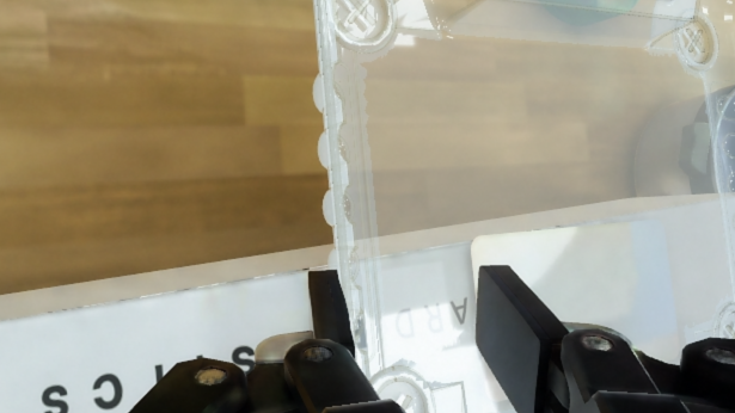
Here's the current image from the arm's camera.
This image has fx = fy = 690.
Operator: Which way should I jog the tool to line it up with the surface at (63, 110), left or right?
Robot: Left.
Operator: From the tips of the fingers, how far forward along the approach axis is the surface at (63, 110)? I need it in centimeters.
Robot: 16.6 cm.
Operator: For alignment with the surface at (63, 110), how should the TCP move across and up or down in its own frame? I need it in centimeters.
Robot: Left 12.8 cm; up 2.0 cm.
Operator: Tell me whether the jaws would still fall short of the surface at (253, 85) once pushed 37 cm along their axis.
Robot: No.
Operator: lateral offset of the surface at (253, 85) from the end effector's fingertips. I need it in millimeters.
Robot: Left 40 mm.
